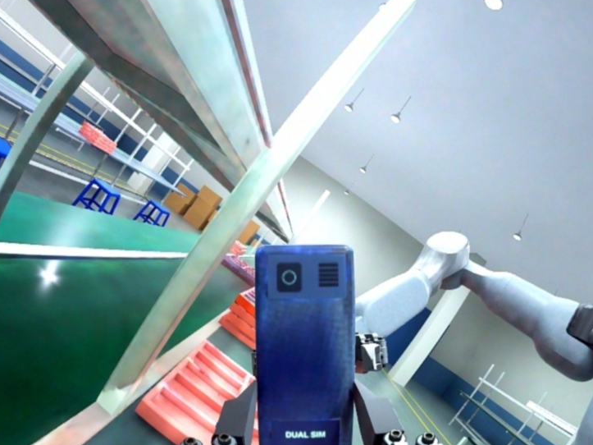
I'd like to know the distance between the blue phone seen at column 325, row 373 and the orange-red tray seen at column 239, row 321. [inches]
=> 39.3 inches
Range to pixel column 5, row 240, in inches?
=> 20.5 inches
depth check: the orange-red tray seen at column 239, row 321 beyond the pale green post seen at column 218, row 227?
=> Yes
